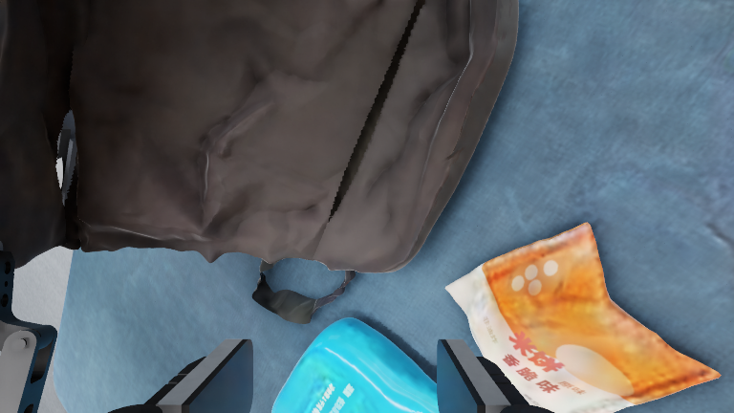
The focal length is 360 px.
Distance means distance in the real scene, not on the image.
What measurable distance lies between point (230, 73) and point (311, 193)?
0.345 ft

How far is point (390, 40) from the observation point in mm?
255

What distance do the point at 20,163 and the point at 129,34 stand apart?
0.327ft

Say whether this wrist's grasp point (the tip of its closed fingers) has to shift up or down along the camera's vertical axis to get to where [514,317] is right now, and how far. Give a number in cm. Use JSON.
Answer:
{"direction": "down", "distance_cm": 2.4}

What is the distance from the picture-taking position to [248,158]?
269 millimetres

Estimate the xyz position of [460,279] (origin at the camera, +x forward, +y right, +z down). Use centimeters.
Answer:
(28.0, 7.2, 5.7)

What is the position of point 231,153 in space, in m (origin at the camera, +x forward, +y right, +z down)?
(0.262, -0.098, -0.039)

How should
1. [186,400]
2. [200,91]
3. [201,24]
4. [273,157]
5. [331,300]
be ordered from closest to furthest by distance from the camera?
[186,400] < [201,24] < [200,91] < [273,157] < [331,300]

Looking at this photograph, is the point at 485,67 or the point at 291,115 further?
the point at 291,115

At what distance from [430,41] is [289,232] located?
0.180 metres

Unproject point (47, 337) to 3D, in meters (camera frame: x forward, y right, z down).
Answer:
(0.181, -0.161, 0.066)

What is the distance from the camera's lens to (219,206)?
0.897ft

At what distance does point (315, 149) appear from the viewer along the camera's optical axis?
0.282 meters

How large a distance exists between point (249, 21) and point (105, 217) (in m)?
0.166

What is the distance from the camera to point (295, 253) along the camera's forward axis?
0.984ft

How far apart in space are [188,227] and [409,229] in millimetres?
163

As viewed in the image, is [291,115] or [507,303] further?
[291,115]

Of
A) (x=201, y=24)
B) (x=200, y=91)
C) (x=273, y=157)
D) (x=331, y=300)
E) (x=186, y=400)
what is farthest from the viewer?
(x=331, y=300)

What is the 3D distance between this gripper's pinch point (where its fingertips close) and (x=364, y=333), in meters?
0.201

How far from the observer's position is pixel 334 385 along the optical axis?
0.933 feet

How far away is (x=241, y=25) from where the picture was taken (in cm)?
23.5

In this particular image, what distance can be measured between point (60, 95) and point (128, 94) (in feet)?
0.128

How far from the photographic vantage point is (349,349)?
28.3 cm

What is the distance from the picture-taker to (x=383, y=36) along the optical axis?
9.96 inches

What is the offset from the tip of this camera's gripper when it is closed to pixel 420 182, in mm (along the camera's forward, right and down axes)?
(148, 44, -66)

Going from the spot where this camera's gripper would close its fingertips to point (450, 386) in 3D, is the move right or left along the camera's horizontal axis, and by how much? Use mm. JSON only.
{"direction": "right", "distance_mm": 28}

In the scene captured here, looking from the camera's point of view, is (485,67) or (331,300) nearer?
(485,67)
